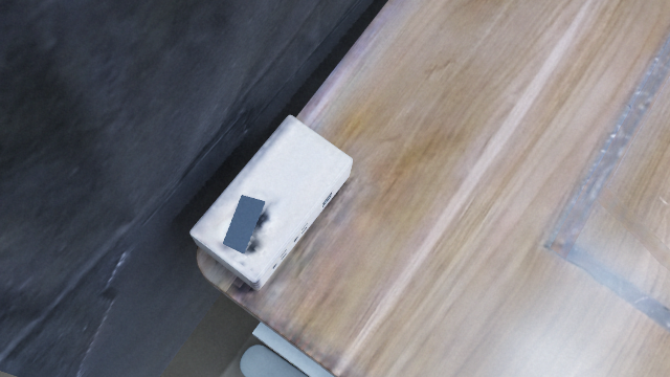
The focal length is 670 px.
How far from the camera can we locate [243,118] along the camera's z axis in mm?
621

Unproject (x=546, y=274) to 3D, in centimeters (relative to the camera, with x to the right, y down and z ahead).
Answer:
(19.6, 8.0, 61.6)

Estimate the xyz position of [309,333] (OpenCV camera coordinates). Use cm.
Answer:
(-2.2, 12.7, 58.4)

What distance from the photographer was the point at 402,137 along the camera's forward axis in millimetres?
645

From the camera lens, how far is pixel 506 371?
588mm

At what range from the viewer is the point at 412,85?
66.2 centimetres

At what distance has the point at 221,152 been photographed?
24.77 inches

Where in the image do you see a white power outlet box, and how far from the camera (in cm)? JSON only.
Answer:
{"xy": [283, 211], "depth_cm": 56.5}

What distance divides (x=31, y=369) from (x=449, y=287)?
1.213ft

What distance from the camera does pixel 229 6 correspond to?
443 millimetres

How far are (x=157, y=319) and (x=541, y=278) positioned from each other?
1.533ft

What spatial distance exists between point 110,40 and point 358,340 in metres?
0.344

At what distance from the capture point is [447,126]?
65.2 cm

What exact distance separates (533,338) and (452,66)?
10.81 inches

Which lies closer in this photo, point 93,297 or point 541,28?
point 93,297

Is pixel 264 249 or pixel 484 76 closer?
pixel 264 249

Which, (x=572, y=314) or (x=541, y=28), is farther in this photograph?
(x=541, y=28)

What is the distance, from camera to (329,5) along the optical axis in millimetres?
622
